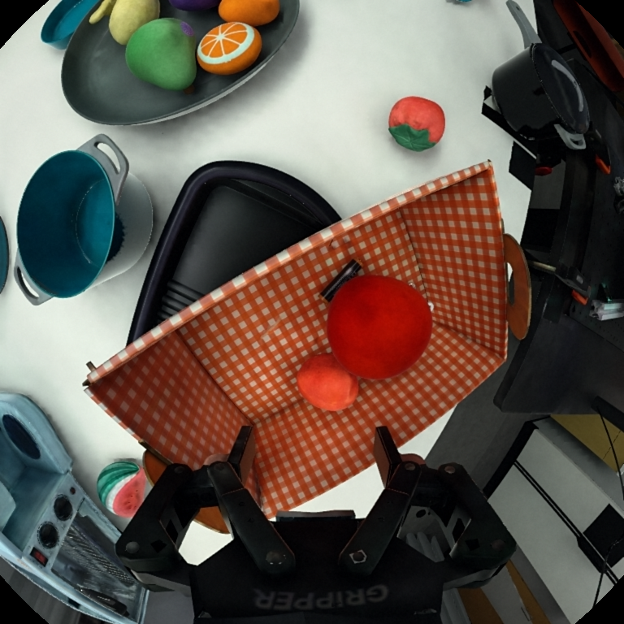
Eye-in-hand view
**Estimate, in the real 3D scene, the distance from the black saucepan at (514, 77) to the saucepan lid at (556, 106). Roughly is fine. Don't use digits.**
Six centimetres

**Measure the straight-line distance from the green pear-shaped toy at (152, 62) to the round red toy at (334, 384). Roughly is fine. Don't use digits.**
Thirty-one centimetres

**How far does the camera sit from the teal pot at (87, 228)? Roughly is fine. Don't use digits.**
Twenty-one centimetres

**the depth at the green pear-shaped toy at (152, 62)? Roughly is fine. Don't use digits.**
Fourteen centimetres

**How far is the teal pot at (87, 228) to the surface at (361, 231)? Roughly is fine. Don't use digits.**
Twenty-seven centimetres

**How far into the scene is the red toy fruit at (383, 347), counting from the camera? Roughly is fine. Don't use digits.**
Seventeen centimetres

